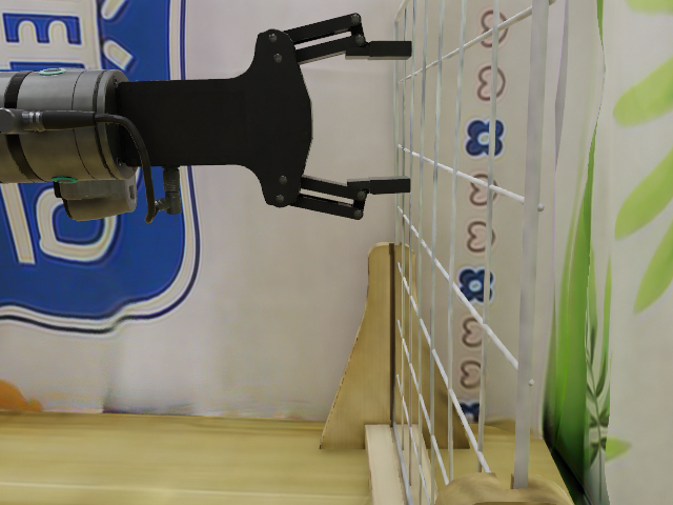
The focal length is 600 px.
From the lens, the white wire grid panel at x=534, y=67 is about 145 mm away.
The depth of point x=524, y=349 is 160 mm.
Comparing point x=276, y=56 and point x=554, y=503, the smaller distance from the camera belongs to point x=554, y=503.
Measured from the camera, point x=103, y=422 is 602 mm away.
